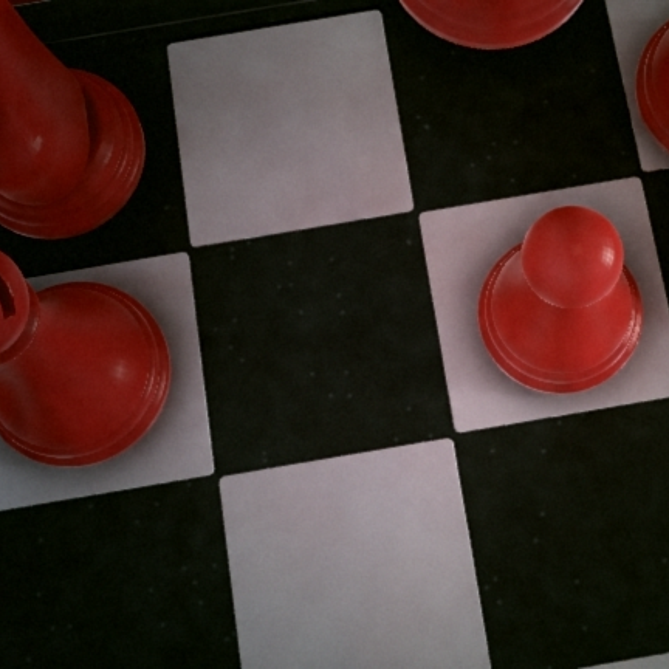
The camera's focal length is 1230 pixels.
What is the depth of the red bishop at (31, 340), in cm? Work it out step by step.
True span ≈ 1.4 cm
Edges: (0, 436), (49, 286)
Span in the image = sqrt((49 - 0)^2 + (436 - 286)^2) = 158 px
Distance = focal length * true span / span in the image = 1230 * 1.4 / 158 = 10.9 cm
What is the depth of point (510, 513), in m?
0.109
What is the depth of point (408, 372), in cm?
11.2
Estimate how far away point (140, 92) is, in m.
0.120
